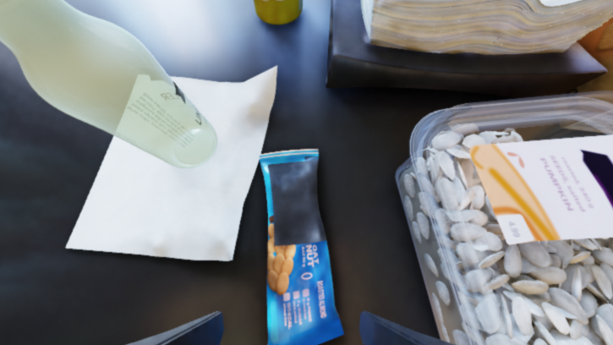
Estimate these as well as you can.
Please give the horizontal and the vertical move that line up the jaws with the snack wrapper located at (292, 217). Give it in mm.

0 millimeters right; 21 millimeters up

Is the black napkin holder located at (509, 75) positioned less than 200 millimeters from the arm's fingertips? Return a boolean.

false

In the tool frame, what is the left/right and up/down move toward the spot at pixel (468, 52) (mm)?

157 millimeters right; 151 millimeters up

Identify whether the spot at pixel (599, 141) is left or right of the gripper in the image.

right

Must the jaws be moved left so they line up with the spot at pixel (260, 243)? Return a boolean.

true

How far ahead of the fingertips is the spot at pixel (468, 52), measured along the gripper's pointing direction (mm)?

around 113 millimeters

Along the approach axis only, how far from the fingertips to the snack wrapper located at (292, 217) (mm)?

around 58 millimeters

